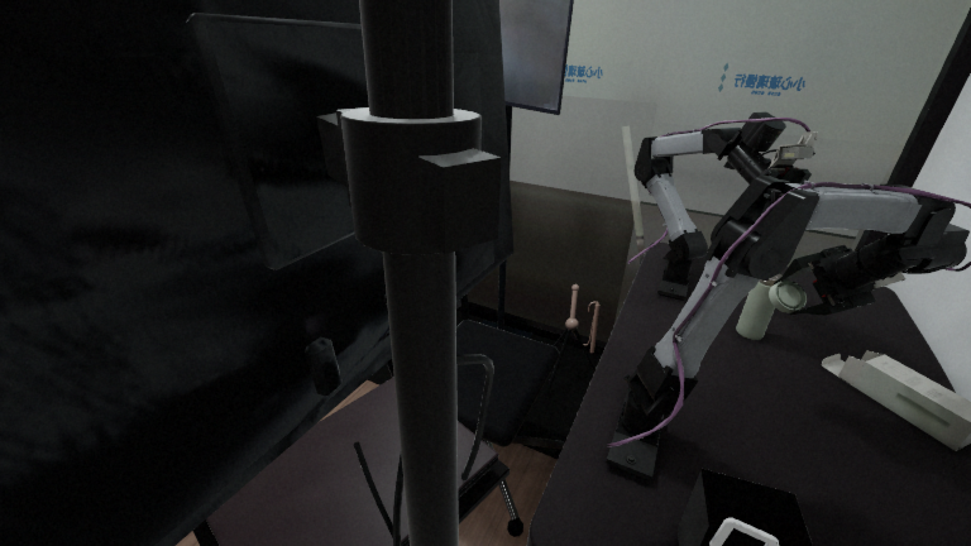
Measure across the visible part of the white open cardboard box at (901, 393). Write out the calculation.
True size ~ 9.2 cm
Endpoints: (891, 410), (915, 371)
Size in the image = sqrt((915 - 891)**2 + (410 - 371)**2) = 46 px
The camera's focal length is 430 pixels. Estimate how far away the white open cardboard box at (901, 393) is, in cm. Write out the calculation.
Depth = focal length * true size / size in the image = 430 * 9.2 / 46 = 86.0 cm
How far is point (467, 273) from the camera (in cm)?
44.0
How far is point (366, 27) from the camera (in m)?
0.151
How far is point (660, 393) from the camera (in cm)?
71.2
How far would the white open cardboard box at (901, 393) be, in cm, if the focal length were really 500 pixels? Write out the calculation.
Depth = focal length * true size / size in the image = 500 * 9.2 / 46 = 100.0 cm
